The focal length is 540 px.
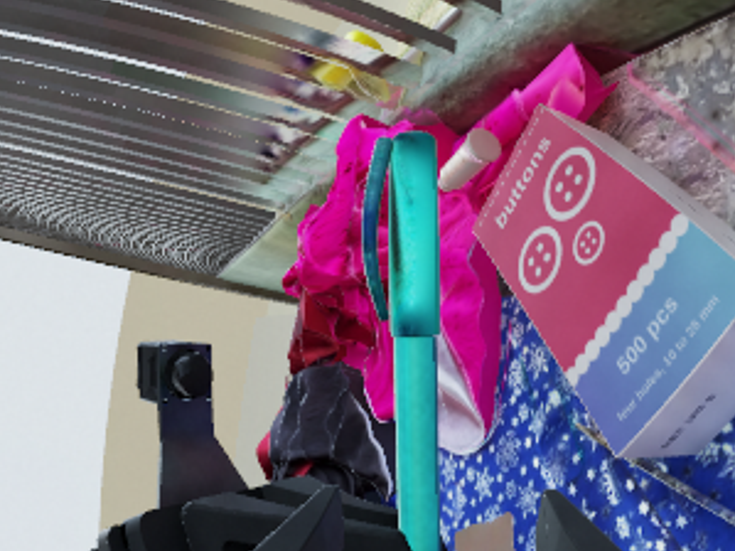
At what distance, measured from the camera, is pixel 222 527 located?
6.01 inches

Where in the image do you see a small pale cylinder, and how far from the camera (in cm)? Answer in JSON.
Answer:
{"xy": [483, 153], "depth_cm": 37.6}

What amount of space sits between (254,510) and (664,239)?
17.4 centimetres

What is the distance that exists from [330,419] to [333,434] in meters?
0.016

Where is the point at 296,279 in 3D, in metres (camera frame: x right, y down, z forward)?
(-0.086, 0.004, 0.655)

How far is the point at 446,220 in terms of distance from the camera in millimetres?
439

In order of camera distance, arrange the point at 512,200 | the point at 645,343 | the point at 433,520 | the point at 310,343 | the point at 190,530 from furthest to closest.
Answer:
the point at 310,343, the point at 512,200, the point at 645,343, the point at 190,530, the point at 433,520

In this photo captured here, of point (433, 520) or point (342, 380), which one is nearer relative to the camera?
point (433, 520)

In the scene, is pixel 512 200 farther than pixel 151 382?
Yes

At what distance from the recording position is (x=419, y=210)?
0.134 m

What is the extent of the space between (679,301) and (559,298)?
70mm

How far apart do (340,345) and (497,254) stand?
0.304 m

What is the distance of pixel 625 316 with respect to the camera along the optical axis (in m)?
0.198

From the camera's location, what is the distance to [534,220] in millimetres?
271

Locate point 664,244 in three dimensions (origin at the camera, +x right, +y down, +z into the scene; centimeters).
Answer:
(11.3, -1.2, 18.5)

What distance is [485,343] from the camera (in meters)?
0.363

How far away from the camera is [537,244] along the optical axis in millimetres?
264

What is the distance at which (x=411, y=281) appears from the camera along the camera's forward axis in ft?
0.434
